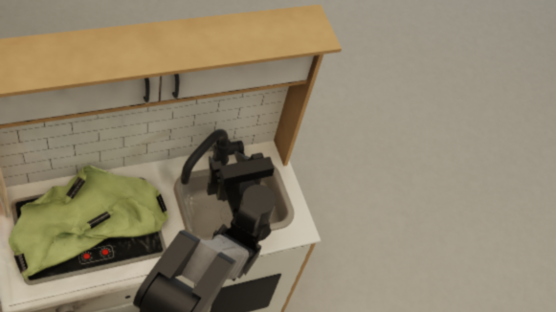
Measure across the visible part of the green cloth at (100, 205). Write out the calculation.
Actual size: about 30.8 cm
Endpoints: (8, 240), (154, 186)
Size in pixels = sqrt((154 - 8)^2 + (240 - 186)^2) = 156 px
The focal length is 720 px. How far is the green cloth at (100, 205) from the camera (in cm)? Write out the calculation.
Distance from the camera = focal length * actual size / size in pixels = 720 * 30.8 / 156 = 142.2 cm
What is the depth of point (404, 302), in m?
2.153
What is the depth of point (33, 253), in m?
1.433
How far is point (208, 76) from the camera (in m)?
1.319
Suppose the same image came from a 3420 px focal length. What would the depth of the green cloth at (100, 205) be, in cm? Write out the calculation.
Distance from the camera = focal length * actual size / size in pixels = 3420 * 30.8 / 156 = 675.2 cm
